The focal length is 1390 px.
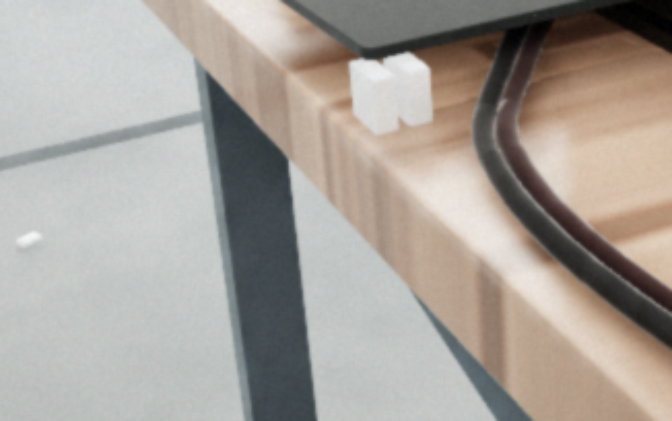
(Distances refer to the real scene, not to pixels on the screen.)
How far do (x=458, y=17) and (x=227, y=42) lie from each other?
0.128 m

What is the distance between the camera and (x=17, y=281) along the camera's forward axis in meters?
1.923

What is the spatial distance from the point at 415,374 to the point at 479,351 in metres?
1.268

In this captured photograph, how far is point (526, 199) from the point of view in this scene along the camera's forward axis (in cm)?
38.8

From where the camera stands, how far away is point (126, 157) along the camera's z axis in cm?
224.9

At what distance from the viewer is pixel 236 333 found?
1.050m

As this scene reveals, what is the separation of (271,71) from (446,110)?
0.084 meters

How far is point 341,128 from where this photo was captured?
459mm

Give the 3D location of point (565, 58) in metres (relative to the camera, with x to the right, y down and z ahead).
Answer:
(0.081, -0.054, 0.492)

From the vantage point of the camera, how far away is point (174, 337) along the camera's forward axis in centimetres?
176.5

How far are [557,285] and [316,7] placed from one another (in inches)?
6.73

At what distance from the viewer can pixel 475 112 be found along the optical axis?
0.444 meters

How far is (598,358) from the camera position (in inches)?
13.05

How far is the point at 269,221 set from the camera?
0.985 metres

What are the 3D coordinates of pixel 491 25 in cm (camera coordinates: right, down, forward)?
(5.2, -6.2, 46.4)

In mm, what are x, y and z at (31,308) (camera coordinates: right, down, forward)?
(-409, 132, 1856)
